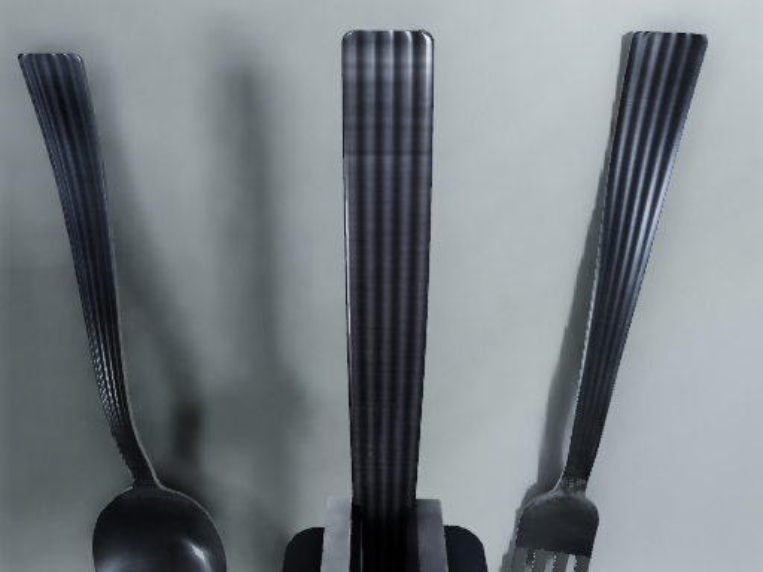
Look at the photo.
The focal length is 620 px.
Please report the distance between the fingertips and the silver cutlery at column 656, row 122. In centimetres, please.
=> The fingertips are 10.6 centimeters from the silver cutlery at column 656, row 122.
